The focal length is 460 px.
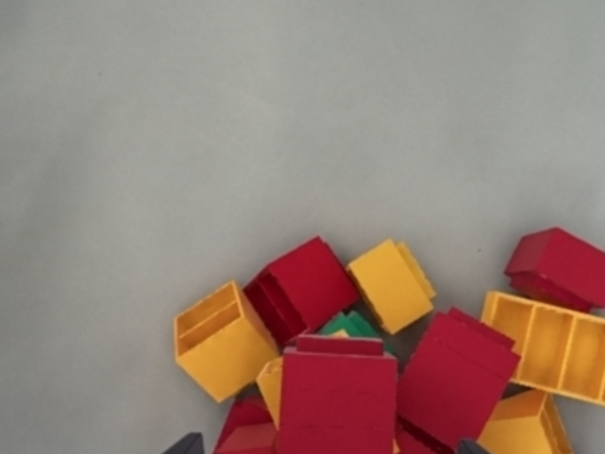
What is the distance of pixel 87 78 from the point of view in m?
0.225

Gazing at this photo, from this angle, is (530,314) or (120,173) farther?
(120,173)

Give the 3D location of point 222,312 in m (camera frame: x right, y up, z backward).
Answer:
(-0.033, -0.036, -0.190)

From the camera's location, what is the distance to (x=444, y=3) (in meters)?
0.221

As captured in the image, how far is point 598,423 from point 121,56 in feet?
0.900

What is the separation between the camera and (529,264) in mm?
176

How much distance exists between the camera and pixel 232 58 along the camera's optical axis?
8.76 inches

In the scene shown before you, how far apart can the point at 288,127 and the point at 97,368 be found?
13.9cm

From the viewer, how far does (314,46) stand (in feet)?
0.725

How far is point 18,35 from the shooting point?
230 millimetres

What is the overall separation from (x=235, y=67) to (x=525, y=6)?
138 mm

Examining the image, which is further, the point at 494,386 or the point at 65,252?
the point at 65,252

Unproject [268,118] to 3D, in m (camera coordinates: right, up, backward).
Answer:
(-0.015, 0.049, -0.217)

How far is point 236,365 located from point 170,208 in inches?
3.11

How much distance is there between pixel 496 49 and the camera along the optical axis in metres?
0.216

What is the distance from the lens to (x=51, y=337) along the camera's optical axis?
209 millimetres

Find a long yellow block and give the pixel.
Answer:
[555, 348]

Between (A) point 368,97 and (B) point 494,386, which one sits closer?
(B) point 494,386

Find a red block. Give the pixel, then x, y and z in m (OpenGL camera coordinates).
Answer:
(349, 401), at (0.013, -0.048, -0.120)
